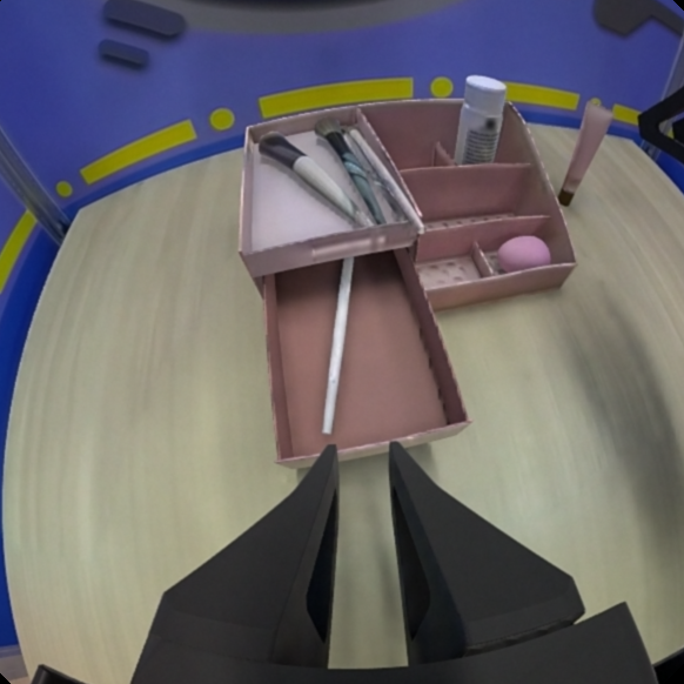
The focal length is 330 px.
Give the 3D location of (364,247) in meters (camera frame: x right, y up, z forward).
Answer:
(0.013, 0.054, 0.180)

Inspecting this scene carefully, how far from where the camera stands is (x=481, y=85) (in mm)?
194

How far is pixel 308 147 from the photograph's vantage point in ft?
0.790

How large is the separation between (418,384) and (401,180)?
0.401ft

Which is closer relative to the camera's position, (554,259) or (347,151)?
(347,151)

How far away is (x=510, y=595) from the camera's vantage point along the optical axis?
0.104ft

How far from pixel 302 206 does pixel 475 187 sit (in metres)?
0.178

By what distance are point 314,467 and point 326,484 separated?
11 millimetres

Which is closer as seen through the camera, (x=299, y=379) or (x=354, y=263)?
(x=299, y=379)

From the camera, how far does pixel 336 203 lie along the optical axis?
0.625 ft

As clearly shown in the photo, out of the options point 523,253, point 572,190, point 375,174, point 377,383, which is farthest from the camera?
point 572,190

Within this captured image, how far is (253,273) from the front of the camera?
18.2 cm

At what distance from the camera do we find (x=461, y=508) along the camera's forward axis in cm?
5.8

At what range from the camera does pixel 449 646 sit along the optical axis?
3.2 cm

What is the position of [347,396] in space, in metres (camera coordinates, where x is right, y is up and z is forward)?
(0.003, -0.031, 0.182)

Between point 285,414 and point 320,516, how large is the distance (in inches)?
4.37

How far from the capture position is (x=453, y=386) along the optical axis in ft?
0.504
